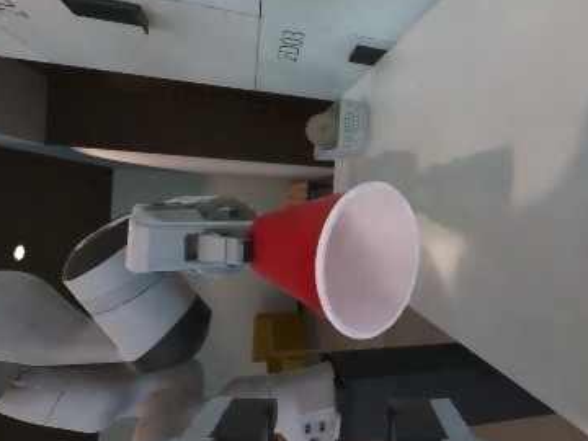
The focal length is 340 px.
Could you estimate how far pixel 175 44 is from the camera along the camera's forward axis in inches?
25.75

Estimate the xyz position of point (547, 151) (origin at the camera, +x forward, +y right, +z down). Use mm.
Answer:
(229, 197, -53)

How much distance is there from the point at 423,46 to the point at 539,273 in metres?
0.335

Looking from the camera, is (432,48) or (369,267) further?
(432,48)

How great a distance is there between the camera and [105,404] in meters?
0.697

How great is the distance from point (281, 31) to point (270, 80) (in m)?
0.252

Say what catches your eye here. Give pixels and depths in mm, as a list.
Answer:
- red cup (358, 267): 266 mm
- locker door (178, 33): 604 mm
- container (355, 147): 641 mm

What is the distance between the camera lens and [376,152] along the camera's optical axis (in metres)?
0.589

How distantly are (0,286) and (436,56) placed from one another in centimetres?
62.2

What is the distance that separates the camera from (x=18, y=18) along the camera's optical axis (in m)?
0.624

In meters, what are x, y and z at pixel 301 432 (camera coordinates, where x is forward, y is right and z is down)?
(0.746, 0.031, 0.438)

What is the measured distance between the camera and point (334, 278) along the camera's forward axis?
0.907 feet

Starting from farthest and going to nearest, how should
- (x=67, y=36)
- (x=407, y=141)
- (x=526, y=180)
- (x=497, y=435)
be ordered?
(x=497, y=435) > (x=67, y=36) > (x=407, y=141) > (x=526, y=180)

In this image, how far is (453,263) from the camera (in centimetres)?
35.1

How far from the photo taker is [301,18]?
500mm

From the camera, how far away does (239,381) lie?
780 millimetres

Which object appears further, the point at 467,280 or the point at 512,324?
the point at 467,280

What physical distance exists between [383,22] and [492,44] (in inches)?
9.17
